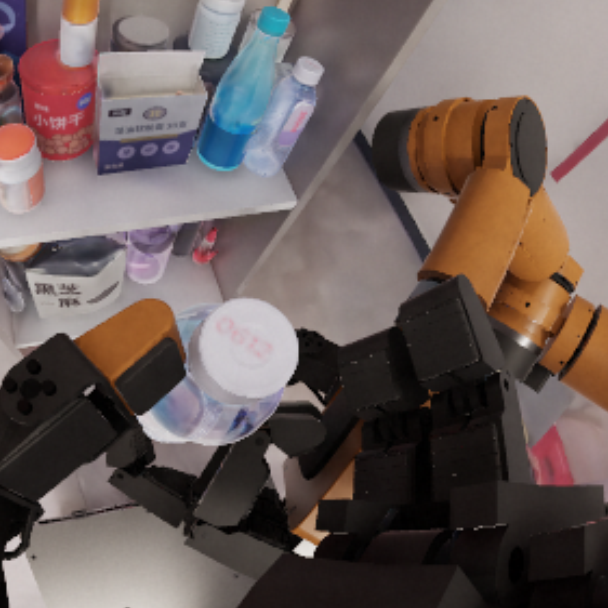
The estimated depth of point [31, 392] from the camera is 8.9 centimeters.
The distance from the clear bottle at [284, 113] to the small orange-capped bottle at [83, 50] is 23.6 centimeters.
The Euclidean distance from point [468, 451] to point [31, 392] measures 11.8 centimeters.
